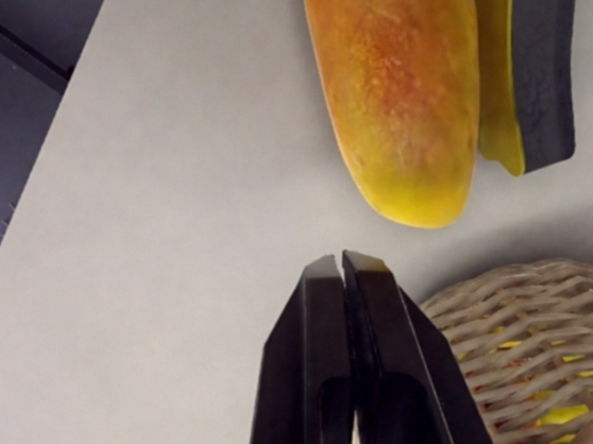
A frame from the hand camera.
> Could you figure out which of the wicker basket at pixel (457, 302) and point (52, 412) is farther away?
Point (52, 412) is deeper.
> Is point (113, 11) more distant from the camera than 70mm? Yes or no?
Yes
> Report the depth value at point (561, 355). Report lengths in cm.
About 12.5cm from the camera.
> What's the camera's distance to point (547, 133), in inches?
4.8in or so.
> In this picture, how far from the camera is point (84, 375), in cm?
I'd say 22.4cm.
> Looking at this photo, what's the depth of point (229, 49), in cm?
14.2cm.
